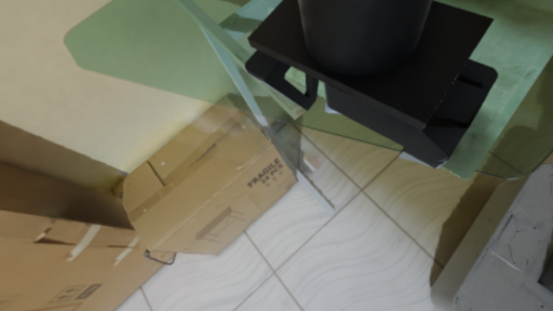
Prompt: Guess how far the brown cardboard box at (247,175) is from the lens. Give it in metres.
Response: The camera is 0.744m from the brown cardboard box at (247,175).

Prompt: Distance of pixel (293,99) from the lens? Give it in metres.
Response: The depth is 0.206m.

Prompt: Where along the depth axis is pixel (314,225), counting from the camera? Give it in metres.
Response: Depth: 0.967m.

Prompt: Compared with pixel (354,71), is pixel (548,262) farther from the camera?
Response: Yes.

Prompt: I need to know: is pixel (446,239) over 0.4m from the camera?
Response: Yes.

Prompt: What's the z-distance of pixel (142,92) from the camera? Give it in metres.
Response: I'd estimate 0.677m.

